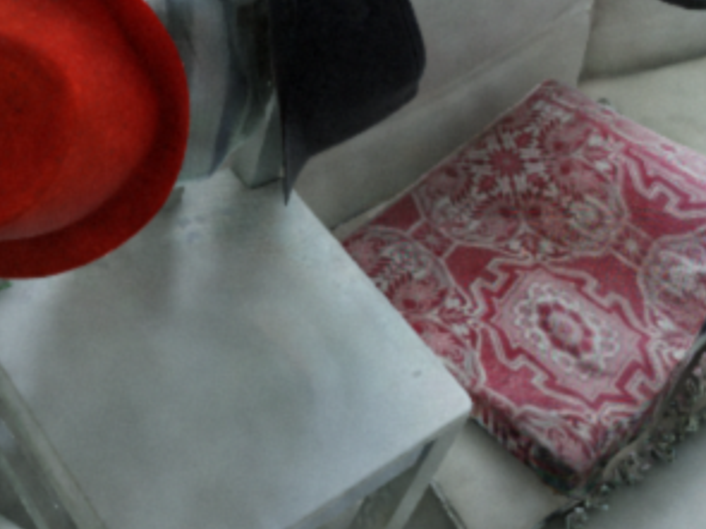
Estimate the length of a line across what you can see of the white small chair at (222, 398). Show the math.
Real size: about 30.7 cm
Opposite edges: (29, 512), (388, 301)
Apparent size = sqrt((388 - 29)^2 + (512 - 301)^2) = 416 px
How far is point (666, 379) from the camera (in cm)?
110.1
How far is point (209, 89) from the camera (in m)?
0.795
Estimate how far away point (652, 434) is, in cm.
112.0
